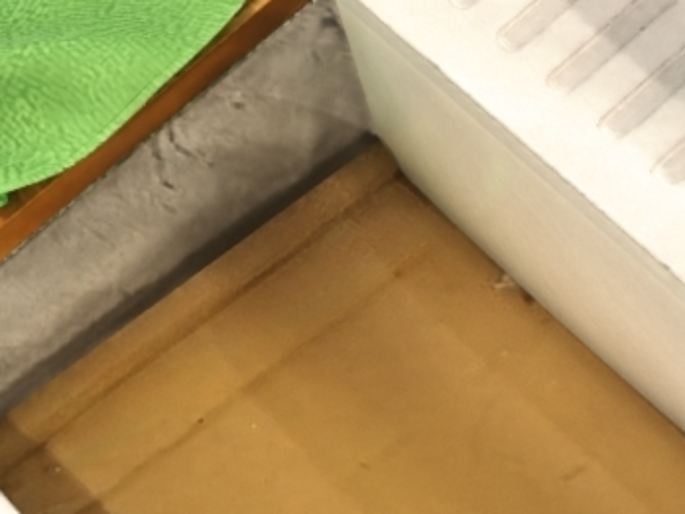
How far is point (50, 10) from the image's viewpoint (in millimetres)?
635

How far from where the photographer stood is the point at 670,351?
24.70 inches

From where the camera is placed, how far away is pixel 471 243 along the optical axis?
2.311 ft

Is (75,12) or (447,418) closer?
(75,12)

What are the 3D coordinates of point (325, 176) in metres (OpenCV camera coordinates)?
(-0.005, -0.023, 0.703)

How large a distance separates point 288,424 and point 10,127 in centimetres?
11.8

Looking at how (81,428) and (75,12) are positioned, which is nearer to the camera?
(75,12)

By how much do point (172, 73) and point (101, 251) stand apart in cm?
5.9

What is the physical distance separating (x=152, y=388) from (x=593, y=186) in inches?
6.03

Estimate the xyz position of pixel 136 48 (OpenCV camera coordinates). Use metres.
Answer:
(-0.051, -0.051, 0.615)

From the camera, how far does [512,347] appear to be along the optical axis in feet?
2.25

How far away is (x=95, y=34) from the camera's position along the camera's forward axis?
61.9cm

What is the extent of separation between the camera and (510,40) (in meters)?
0.61

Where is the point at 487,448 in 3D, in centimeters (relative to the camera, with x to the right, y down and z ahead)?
(3.9, 5.1, 66.9)

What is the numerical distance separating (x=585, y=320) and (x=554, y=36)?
0.305 ft

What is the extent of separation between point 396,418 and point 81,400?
86 mm

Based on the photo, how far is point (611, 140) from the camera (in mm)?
594

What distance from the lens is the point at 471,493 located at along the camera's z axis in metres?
0.66

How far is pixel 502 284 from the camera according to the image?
0.70 meters

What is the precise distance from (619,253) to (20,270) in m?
0.15
